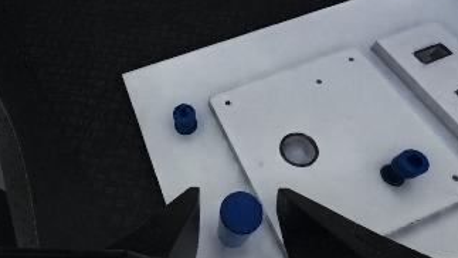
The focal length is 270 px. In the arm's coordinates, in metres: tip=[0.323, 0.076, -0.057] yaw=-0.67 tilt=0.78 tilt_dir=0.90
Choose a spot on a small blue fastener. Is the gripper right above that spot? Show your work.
Small blue fastener: at (400, 165)
Where the gripper would land: (230, 220)
Offset right in the image ≈ 0.079 m
Offset up in the image ≈ 0.022 m
Image right, in the arm's axes = (cos(yaw), sin(yaw)) = (cos(-0.67), sin(-0.67)) = (0.784, -0.621)
Image up, in the arm's axes = (-sin(yaw), cos(yaw)) = (0.621, 0.784)
Move = offset right × image right + offset up × image up = 0.079 × (0.784, -0.621) + 0.022 × (0.621, 0.784) = (0.076, -0.032) m
Target = tip + move = (0.323, 0.076) + (0.076, -0.032) = (0.399, 0.044) m
Distance to move = √(0.076² + (-0.032)²) = 0.082 m
Lined up (within 0.02 m)? 0.082 ≥ 0.02, so no
